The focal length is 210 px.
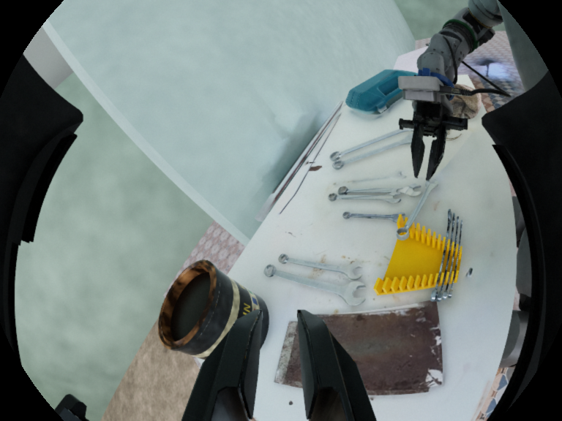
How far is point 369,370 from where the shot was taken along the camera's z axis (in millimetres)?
168

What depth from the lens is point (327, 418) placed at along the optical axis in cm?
4.1

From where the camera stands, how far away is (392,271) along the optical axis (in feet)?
0.789

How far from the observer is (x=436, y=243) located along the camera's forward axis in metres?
0.221

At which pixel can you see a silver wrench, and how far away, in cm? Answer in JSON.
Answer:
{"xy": [427, 185], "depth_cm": 27.8}

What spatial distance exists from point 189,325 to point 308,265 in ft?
0.694

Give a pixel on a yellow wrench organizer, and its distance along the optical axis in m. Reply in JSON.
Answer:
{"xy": [418, 269], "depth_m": 0.217}

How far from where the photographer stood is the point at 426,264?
0.700ft

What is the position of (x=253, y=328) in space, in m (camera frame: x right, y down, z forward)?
(-0.010, 0.043, 0.067)

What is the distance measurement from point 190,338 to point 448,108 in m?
0.440

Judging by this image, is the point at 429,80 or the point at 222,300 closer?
the point at 429,80

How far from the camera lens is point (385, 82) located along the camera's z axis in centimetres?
48.3

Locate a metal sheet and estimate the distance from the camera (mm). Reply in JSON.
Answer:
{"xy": [278, 374], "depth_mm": 226}

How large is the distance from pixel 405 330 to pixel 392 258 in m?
0.103

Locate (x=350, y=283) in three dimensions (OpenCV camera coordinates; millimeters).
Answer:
(96, 101, 263)

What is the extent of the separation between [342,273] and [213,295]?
0.182 m

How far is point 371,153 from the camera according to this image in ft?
1.405

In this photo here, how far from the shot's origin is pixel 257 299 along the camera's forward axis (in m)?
0.319

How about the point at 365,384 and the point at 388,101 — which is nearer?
the point at 365,384

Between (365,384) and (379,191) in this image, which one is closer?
(365,384)

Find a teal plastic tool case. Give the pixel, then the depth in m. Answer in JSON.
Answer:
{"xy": [382, 83], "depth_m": 0.483}
